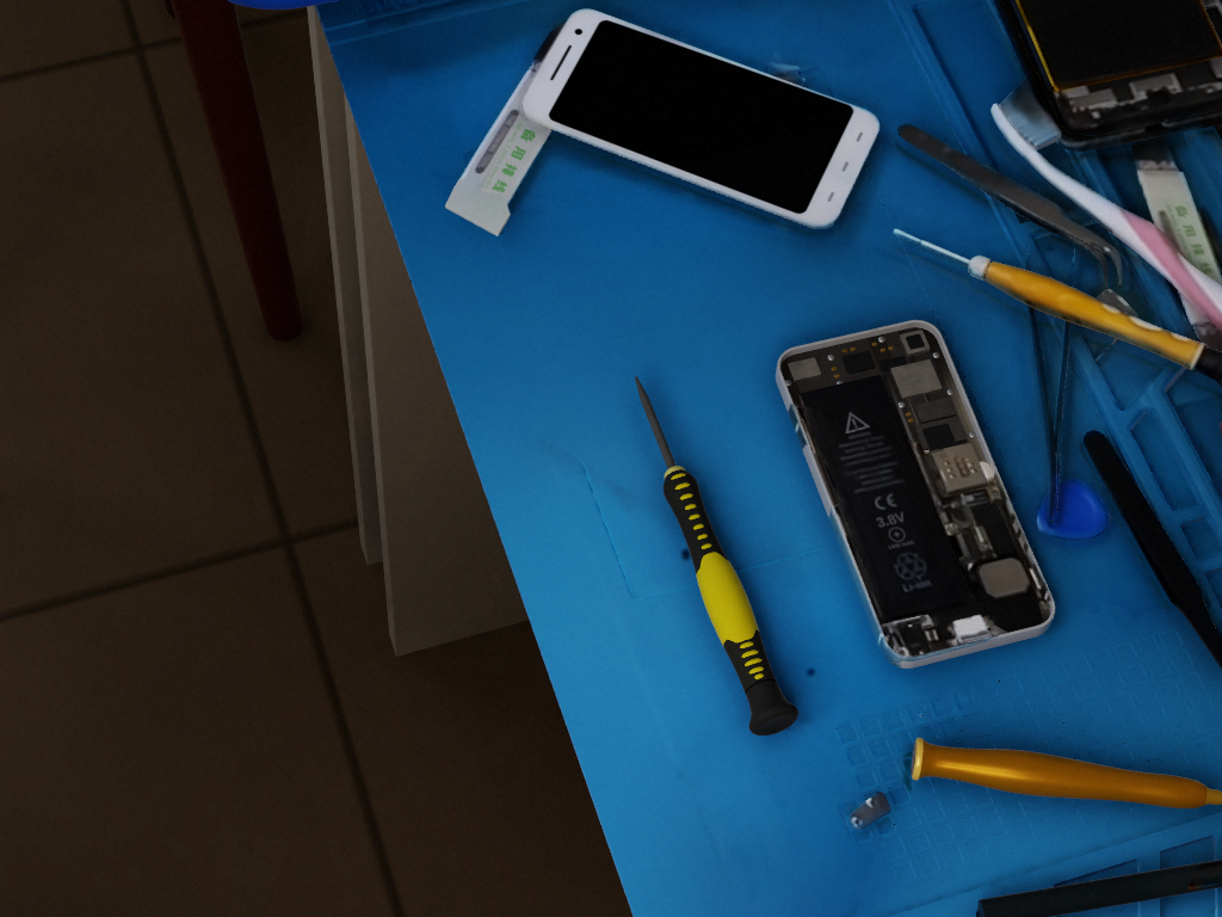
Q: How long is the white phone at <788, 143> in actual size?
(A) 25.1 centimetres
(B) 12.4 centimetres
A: (B)
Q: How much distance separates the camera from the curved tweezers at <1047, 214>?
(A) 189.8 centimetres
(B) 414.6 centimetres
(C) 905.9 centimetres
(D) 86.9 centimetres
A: (D)
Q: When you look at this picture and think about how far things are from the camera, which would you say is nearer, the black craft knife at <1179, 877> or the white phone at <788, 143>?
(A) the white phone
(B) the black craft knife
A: (B)
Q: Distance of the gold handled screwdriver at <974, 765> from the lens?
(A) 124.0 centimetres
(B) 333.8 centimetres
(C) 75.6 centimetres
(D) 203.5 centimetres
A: (C)
